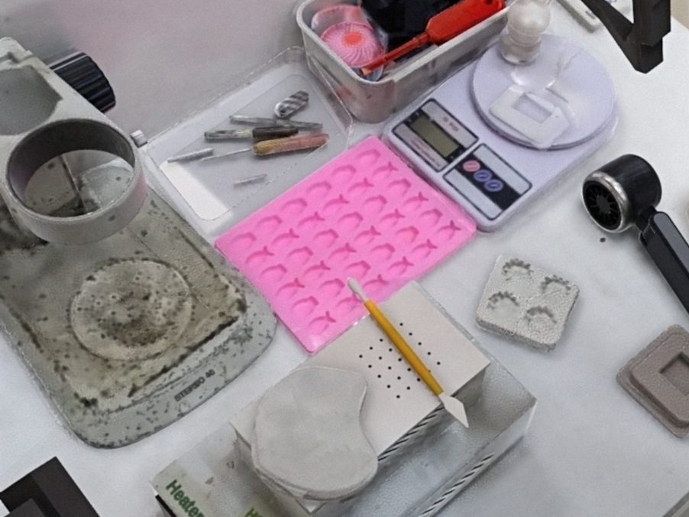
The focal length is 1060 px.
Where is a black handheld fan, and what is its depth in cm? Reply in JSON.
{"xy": [615, 206], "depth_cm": 96.1}
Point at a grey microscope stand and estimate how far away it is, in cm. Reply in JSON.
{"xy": [72, 288], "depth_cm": 88.6}
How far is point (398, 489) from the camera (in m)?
0.771
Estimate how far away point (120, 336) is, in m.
0.870
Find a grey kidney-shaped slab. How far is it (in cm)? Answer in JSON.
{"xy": [323, 403], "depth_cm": 71.6}
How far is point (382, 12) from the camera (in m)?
1.029
